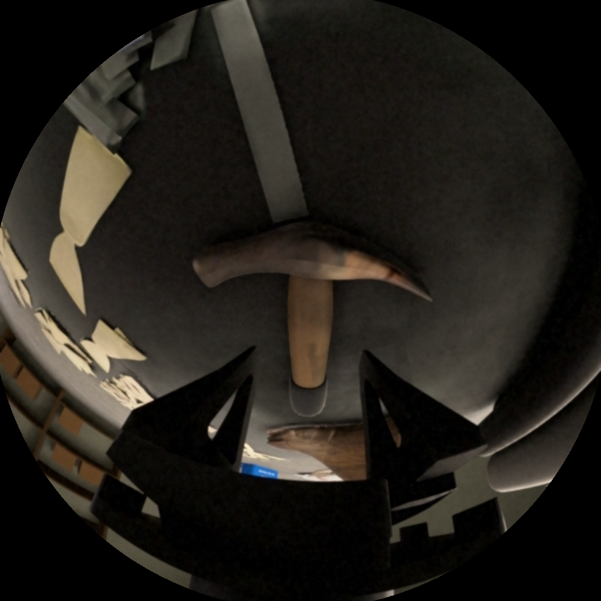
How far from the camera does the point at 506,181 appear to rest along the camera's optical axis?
0.225 feet

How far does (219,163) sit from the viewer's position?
0.279 feet

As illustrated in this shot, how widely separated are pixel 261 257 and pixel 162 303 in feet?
0.36

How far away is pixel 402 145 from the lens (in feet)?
0.24

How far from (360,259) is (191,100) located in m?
0.12

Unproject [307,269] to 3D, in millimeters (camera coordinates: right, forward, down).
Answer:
(3, 94, -14)

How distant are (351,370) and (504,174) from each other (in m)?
0.19

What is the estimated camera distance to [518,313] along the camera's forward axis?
127 millimetres

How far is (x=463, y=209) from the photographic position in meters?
0.09

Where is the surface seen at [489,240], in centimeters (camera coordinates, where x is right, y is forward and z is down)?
(12.1, 9.5, -3.8)

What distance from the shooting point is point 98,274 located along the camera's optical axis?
0.13 m

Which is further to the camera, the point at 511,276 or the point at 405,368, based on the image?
the point at 405,368

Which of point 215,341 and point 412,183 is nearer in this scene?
point 412,183

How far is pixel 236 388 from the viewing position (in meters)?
0.08

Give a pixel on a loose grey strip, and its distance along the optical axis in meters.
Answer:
(279, 188), 0.091 meters

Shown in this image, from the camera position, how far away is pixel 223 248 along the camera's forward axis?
0.10m

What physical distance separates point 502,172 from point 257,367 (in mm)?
185

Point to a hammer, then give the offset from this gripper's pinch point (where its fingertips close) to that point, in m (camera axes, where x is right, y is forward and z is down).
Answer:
(324, 243), offset (0.005, -0.028, -0.055)

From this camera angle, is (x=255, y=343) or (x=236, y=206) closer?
(x=236, y=206)
